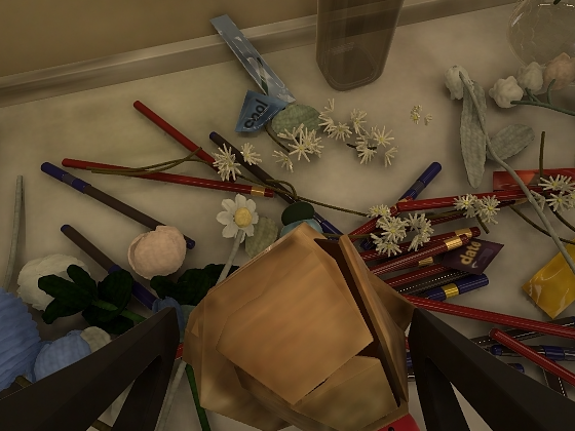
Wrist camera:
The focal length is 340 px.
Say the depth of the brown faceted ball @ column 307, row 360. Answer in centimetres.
The camera is 8.4 cm from the brown faceted ball @ column 307, row 360.
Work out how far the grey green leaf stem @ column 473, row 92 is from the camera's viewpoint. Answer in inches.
Depth: 11.5 in.
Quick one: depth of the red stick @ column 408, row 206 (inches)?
Close to 9.8 in.
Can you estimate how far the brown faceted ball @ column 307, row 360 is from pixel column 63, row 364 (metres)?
Somewhere around 0.186 m.
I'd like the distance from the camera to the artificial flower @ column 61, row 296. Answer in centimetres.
22.2 cm or so.
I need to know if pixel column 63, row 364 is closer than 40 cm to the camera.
Yes.
